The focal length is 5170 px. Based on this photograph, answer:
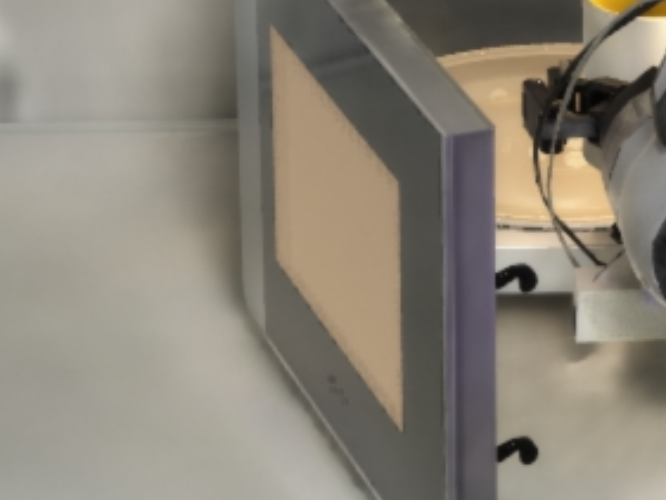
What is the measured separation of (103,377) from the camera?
275.4cm

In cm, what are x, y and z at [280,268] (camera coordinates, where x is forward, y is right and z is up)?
(271.2, -2.7, -1.0)

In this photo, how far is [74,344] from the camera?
2793 millimetres

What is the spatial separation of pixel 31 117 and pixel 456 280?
0.694 meters

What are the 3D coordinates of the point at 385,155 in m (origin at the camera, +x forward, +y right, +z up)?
(2.487, 0.025, 0.046)

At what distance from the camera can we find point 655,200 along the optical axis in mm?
2536

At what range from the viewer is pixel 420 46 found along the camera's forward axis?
8.176 feet

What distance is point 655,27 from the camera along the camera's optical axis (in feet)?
9.262

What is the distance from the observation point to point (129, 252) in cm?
290.5

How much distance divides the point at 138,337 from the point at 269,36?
0.216 m

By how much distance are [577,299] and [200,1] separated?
16.87 inches

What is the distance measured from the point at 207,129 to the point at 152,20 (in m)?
0.075

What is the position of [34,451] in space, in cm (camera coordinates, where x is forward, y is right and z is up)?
(267.4, -15.4, -10.4)

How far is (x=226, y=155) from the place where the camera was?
3.032 metres

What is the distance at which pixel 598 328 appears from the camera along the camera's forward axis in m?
2.719

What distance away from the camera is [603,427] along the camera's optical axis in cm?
268.6
